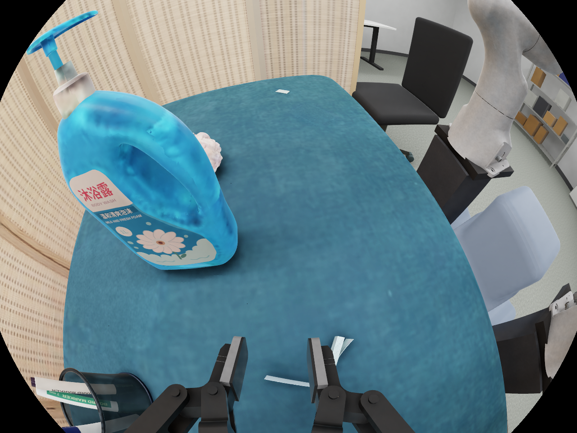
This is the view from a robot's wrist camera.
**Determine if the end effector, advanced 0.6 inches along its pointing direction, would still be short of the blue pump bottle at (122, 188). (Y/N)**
Y

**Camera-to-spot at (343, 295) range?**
9.5 inches

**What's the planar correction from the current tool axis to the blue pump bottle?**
left: 4.6 inches; up: 3.9 inches

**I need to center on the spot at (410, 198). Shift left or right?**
right

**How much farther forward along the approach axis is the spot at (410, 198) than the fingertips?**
8.7 inches

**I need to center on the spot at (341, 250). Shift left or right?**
right

